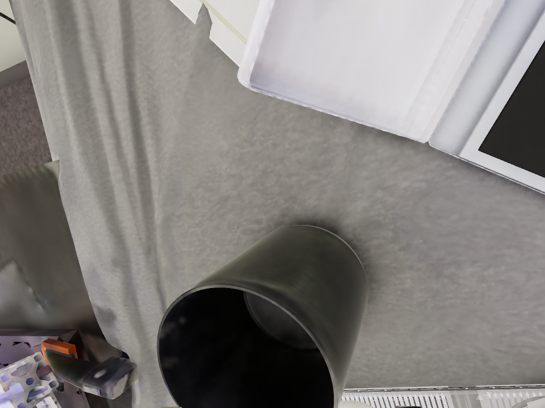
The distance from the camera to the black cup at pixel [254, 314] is 0.219 meters.
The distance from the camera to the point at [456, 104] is 0.182 meters.
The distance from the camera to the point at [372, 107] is 0.157 meters.
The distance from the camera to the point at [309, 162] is 0.220 meters.
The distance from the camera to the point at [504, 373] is 0.200 meters.
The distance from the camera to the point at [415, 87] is 0.170 meters.
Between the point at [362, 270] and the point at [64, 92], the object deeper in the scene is the point at [64, 92].
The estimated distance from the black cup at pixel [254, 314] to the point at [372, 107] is 0.141 meters.
